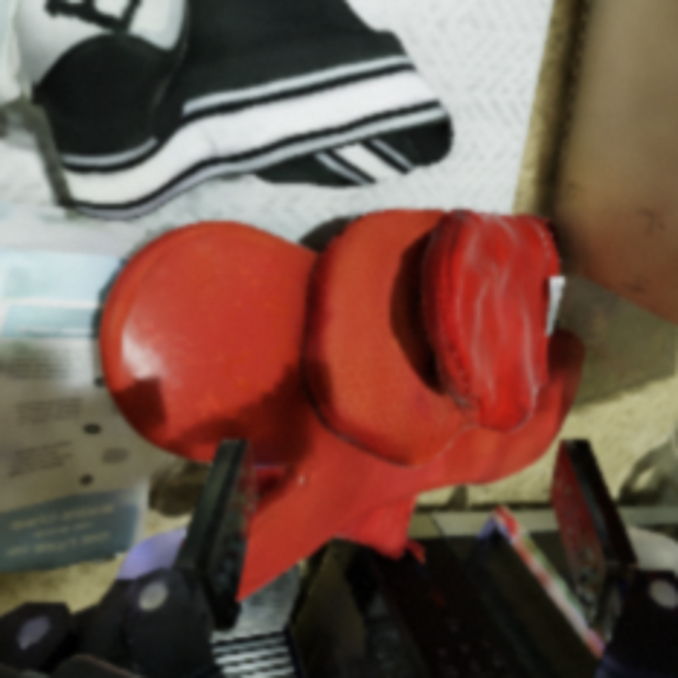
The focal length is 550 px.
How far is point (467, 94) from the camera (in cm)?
33.4
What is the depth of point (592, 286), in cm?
46.2
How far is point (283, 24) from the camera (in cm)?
24.0
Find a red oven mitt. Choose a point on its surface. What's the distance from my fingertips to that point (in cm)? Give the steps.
Where the fingertips would meet: at (403, 441), depth ≈ 15.2 cm
Red oven mitt: at (467, 330), depth ≈ 26.0 cm
Forward = object depth − fingertip depth = 26.0 − 15.2 = 10.8 cm
Right of the fingertips ≈ 3.2 cm
Down from the fingertips ≈ -2.7 cm
Total distance = √(forward² + right² + down²) = √(10.8² + 3.2² + (-2.7)²) = 11.6 cm
